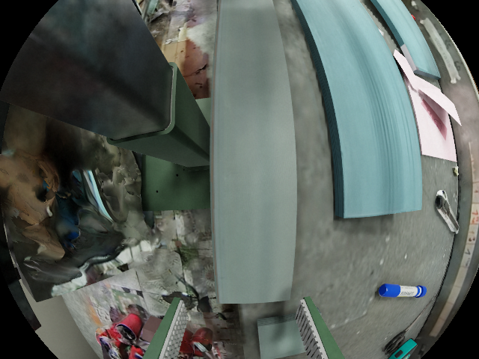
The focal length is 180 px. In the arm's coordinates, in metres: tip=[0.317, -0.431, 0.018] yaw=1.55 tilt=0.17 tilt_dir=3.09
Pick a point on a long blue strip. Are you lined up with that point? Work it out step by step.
Long blue strip: at (359, 155)
Going straight down, the gripper lands at: (241, 290)
Error right in the image ≈ 0.096 m
Error up in the image ≈ 0.112 m
Image right, in the arm's axes = (cos(yaw), sin(yaw)) = (cos(1.55), sin(1.55)) = (0.021, 1.000)
Image up, in the arm's axes = (-sin(yaw), cos(yaw)) = (-1.000, 0.021)
Move = error right * image right + error up * image up = 0.096 * (0.021, 1.000) + 0.112 * (-1.000, 0.021) = (-0.110, 0.098) m
Target = tip + move = (0.317, -0.431) + (-0.110, 0.098) = (0.207, -0.333) m
Length of the move = sqrt((-0.110)^2 + 0.098^2) = 0.147 m
Lined up (within 0.02 m)? 0.147 >= 0.02, so no
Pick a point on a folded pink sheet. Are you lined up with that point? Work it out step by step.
Folded pink sheet: at (430, 145)
Going straight down, the gripper lands at: (241, 290)
Error right in the image ≈ 0.268 m
Error up in the image ≈ 0.141 m
Image right, in the arm's axes = (cos(yaw), sin(yaw)) = (cos(1.55), sin(1.55)) = (0.021, 1.000)
Image up, in the arm's axes = (-sin(yaw), cos(yaw)) = (-1.000, 0.021)
Move = error right * image right + error up * image up = 0.268 * (0.021, 1.000) + 0.141 * (-1.000, 0.021) = (-0.135, 0.271) m
Target = tip + move = (0.317, -0.431) + (-0.135, 0.271) = (0.182, -0.160) m
Length of the move = sqrt((-0.135)^2 + 0.271^2) = 0.303 m
Lined up (within 0.02 m)? 0.303 >= 0.02, so no
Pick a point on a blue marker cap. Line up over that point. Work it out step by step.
Blue marker cap: at (386, 292)
Going straight down, the gripper lands at: (241, 290)
Error right in the image ≈ 0.167 m
Error up in the image ≈ -0.038 m
Image right, in the arm's axes = (cos(yaw), sin(yaw)) = (cos(1.55), sin(1.55)) = (0.021, 1.000)
Image up, in the arm's axes = (-sin(yaw), cos(yaw)) = (-1.000, 0.021)
Move = error right * image right + error up * image up = 0.167 * (0.021, 1.000) + (-0.038) * (-1.000, 0.021) = (0.042, 0.166) m
Target = tip + move = (0.317, -0.431) + (0.042, 0.166) = (0.359, -0.265) m
Length of the move = sqrt(0.042^2 + 0.166^2) = 0.171 m
Lined up already (within 0.02 m)? 0.171 >= 0.02, so no
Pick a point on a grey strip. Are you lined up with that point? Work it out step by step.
Grey strip: at (263, 240)
Going straight down, the gripper lands at: (241, 290)
Error right in the image ≈ 0.016 m
Error up in the image ≈ 0.046 m
Image right, in the arm's axes = (cos(yaw), sin(yaw)) = (cos(1.55), sin(1.55)) = (0.021, 1.000)
Image up, in the arm's axes = (-sin(yaw), cos(yaw)) = (-1.000, 0.021)
Move = error right * image right + error up * image up = 0.016 * (0.021, 1.000) + 0.046 * (-1.000, 0.021) = (-0.046, 0.017) m
Target = tip + move = (0.317, -0.431) + (-0.046, 0.017) = (0.271, -0.414) m
Length of the move = sqrt((-0.046)^2 + 0.017^2) = 0.049 m
Lined up (within 0.02 m)? 0.049 >= 0.02, so no
